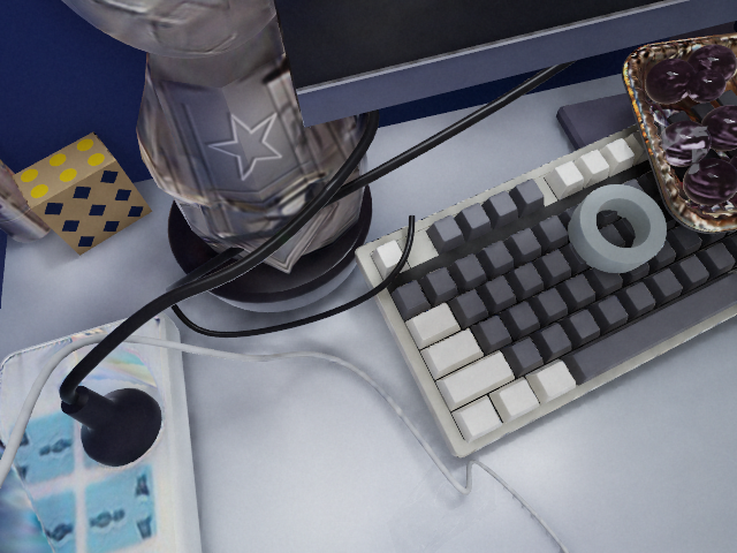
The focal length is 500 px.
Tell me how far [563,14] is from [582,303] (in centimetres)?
16.6

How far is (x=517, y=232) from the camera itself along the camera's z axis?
1.026ft

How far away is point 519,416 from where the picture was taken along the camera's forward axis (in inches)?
10.98

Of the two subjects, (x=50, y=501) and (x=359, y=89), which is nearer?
(x=359, y=89)

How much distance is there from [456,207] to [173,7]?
199 millimetres

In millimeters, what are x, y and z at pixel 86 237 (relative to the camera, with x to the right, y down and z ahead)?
(-205, -28, 365)

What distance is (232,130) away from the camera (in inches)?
8.51

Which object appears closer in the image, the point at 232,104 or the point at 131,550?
the point at 232,104

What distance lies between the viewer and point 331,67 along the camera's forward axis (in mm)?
172

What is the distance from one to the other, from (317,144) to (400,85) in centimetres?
6.8

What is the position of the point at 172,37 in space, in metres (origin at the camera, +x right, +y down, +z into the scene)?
(-0.069, -0.085, 0.178)

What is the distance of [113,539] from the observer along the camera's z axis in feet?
0.807

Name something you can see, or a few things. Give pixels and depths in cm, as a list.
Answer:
- tan patterned box (88, 195): 34.2 cm
- thin white cable (394, 404): 29.3 cm

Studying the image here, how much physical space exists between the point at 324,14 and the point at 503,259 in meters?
0.182

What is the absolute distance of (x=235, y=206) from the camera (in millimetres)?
252

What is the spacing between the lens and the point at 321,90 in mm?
177

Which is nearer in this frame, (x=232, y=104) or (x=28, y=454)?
(x=232, y=104)

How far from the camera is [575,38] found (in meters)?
0.191
